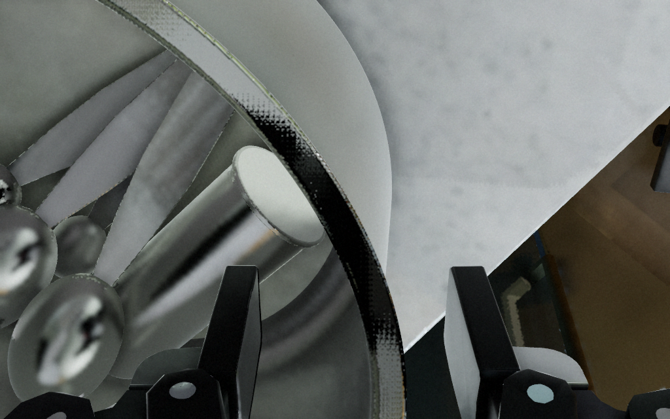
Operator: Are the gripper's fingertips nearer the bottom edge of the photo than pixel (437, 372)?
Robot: No.
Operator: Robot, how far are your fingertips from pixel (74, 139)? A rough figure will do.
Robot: 10 cm in a straight line.
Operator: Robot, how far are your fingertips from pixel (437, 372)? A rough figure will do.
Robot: 32 cm in a straight line.
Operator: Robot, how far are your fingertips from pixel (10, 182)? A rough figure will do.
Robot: 12 cm in a straight line.
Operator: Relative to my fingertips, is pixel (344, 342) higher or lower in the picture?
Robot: In the picture, pixel (344, 342) appears lower than the fingertips.
